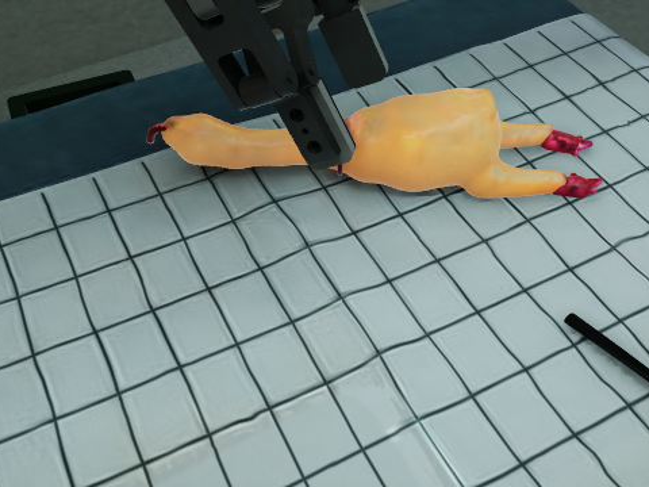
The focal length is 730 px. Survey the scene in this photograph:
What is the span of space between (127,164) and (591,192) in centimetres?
34.0

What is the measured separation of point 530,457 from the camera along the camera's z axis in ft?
1.33

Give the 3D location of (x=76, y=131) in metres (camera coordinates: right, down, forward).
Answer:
(-0.194, -0.087, 0.571)

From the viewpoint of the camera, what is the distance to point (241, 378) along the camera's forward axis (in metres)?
0.43

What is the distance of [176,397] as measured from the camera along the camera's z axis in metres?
0.42

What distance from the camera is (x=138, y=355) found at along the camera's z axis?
438mm

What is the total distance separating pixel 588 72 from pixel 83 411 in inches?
19.07

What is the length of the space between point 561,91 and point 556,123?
43 mm

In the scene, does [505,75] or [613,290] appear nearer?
[613,290]

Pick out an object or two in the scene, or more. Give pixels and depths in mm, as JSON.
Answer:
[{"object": "orange rubber chicken", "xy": [427, 138], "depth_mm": 496}]

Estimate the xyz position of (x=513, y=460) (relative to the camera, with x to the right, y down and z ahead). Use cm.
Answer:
(10.3, 11.9, 40.3)

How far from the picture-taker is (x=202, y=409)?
417mm

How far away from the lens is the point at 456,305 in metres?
0.47

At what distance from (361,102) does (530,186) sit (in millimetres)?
157

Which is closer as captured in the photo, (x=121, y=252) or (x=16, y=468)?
(x=16, y=468)

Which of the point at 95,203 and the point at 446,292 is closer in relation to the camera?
the point at 446,292

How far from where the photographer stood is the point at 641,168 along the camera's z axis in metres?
0.55

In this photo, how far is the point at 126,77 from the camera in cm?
149.9
